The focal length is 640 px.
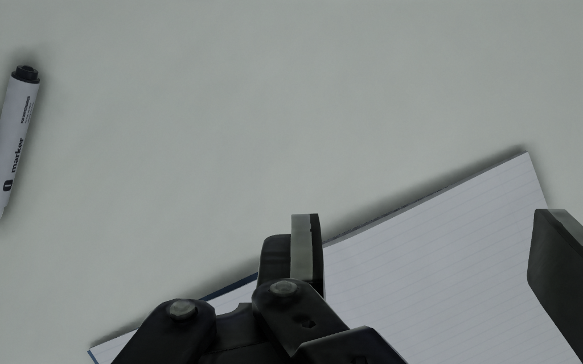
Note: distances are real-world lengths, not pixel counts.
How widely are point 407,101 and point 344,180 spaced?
0.230 ft

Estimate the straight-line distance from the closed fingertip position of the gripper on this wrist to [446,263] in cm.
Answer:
31.1

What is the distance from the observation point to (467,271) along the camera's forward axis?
470 millimetres

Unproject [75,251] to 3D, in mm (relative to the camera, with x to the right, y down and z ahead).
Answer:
(-154, 50, 454)

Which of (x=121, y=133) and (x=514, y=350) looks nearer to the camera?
(x=121, y=133)

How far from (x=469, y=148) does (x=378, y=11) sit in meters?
0.117

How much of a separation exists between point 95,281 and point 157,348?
1.250ft

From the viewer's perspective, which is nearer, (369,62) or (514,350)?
(369,62)

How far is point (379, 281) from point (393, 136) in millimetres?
106

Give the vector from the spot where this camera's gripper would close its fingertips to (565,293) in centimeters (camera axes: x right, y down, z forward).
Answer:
(2.6, 0.9, -2.7)

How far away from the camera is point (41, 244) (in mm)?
451

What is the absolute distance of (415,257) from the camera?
0.461 meters

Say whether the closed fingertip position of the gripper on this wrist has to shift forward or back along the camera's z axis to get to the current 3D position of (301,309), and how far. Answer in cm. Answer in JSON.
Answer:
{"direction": "back", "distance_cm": 5.6}

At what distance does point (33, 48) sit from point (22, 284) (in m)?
0.169

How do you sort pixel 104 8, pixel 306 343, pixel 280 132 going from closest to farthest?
pixel 306 343 → pixel 104 8 → pixel 280 132

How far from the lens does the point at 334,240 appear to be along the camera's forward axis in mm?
458

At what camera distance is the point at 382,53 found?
428 millimetres

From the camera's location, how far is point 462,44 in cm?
43.0

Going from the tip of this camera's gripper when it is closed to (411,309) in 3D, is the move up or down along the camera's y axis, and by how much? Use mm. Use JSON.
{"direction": "down", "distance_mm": 79}

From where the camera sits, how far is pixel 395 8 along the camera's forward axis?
420 mm

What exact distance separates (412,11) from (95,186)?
24.5cm

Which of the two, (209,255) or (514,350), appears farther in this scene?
(514,350)

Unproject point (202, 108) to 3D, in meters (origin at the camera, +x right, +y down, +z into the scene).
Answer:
(-0.060, -0.049, 0.431)

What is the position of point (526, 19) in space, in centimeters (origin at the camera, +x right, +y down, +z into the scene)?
(15.8, -10.9, 42.9)

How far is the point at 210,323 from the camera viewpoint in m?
0.110

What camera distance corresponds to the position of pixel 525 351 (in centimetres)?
49.7

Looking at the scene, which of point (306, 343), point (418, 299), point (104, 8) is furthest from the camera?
point (418, 299)
